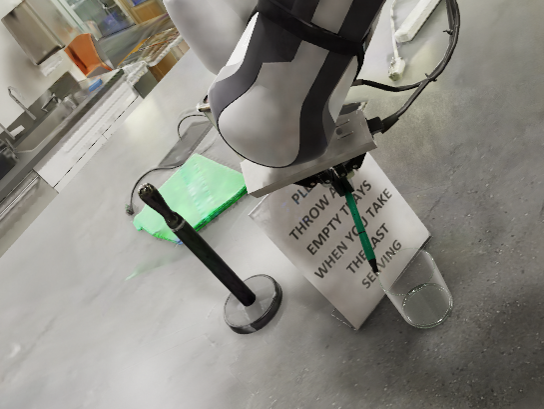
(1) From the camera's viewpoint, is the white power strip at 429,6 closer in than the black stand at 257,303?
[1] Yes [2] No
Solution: [2]
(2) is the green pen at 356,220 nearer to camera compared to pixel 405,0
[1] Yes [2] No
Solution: [1]
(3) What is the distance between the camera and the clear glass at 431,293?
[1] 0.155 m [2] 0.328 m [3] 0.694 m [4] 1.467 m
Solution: [3]
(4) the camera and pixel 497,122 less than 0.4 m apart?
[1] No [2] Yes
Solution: [1]
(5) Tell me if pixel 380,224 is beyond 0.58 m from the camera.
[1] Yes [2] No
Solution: [1]
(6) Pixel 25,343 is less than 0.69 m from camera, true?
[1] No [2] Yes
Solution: [1]
